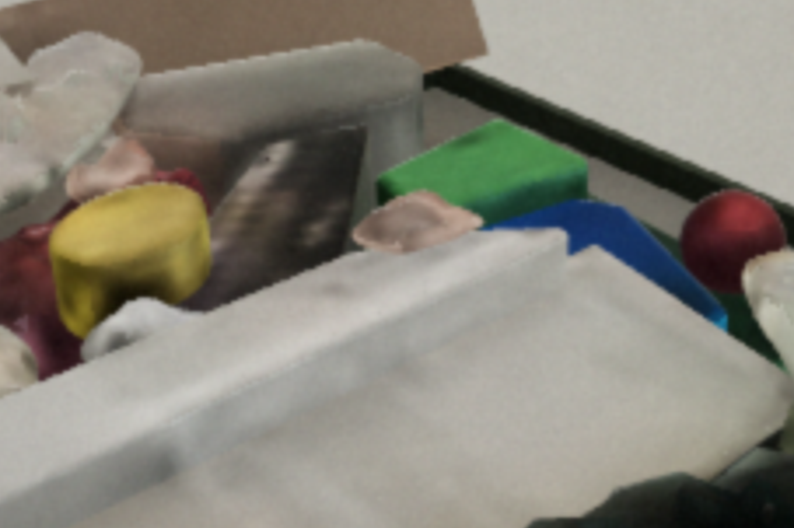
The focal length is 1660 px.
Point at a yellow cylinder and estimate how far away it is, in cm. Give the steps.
Position in the image: (134, 232)
Endpoints: (56, 280), (208, 223)
Apparent size = √((208 - 56)² + (280 - 223)²) = 162 px
Physical size ≈ 3.9 cm
Distance = focal length × physical size / apparent size = 1660 × 3.9 / 162 = 40.0 cm
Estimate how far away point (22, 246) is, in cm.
43.2
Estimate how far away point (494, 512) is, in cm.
31.6
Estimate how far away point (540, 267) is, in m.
0.377
